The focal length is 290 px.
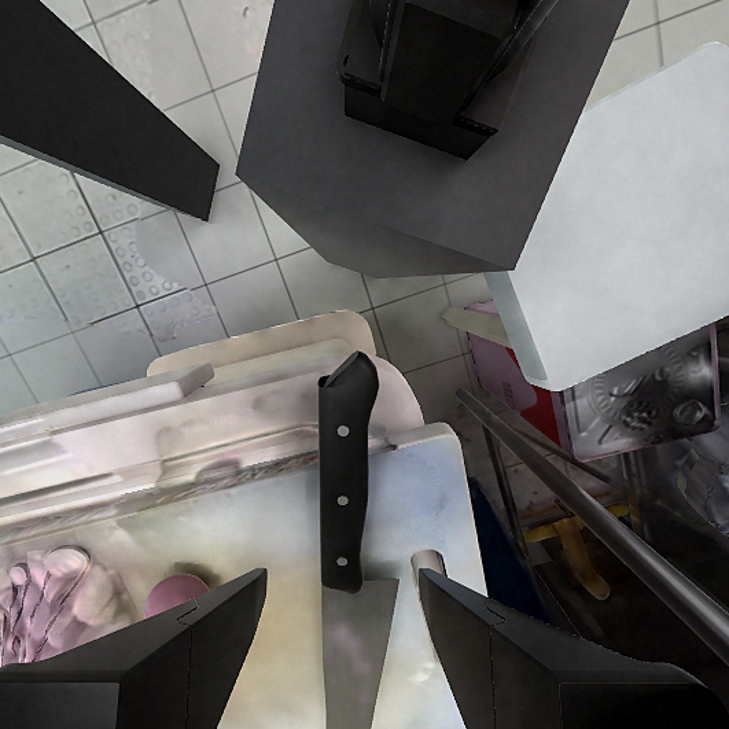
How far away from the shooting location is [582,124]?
0.964 feet

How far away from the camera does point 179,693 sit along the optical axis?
0.068 meters

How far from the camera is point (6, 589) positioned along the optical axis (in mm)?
156

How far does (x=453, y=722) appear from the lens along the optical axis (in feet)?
0.686

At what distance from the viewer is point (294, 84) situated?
109 mm

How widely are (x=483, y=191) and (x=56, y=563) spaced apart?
0.289 meters

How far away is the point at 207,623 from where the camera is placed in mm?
78

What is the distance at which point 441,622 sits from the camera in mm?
102

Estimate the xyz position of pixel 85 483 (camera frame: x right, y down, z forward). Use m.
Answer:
(-0.167, 0.068, 0.163)

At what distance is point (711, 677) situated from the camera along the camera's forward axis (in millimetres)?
770

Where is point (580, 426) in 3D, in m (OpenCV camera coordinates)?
(0.343, 0.091, 0.510)

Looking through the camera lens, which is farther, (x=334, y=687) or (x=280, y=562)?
(x=334, y=687)

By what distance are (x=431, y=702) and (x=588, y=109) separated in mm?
522

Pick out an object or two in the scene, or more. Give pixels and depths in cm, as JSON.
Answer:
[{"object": "knife", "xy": [345, 504], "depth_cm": 13.2}, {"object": "white stool", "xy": [596, 268], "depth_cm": 34.2}]

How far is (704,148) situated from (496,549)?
77.5 cm

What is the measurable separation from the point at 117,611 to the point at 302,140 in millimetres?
261

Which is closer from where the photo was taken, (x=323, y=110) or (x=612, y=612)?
(x=323, y=110)
